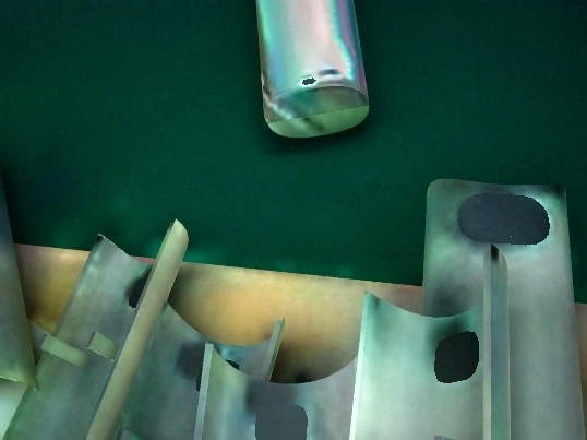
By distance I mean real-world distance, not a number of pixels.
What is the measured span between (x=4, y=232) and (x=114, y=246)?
35mm

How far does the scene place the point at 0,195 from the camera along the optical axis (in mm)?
212

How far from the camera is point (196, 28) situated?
0.261 metres

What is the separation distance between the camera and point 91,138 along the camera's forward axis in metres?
0.239

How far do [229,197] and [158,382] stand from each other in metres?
0.068

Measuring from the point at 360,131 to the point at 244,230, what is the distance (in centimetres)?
5.1

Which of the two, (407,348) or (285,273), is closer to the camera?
(407,348)

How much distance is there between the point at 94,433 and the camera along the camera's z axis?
14.7cm

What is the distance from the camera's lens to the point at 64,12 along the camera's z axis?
0.286 metres

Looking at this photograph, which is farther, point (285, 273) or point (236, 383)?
point (285, 273)

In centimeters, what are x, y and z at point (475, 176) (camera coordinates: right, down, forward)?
(5.5, -1.3, 19.5)

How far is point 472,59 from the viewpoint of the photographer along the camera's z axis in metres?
0.221

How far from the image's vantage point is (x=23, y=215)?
22.5 centimetres

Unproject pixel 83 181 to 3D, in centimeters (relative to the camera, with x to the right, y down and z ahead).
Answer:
(-7.2, -1.3, 22.8)

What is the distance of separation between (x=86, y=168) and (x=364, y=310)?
0.134m

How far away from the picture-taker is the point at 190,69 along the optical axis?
0.249 meters

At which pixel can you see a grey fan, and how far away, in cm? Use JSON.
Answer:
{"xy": [295, 9], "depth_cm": 20.8}
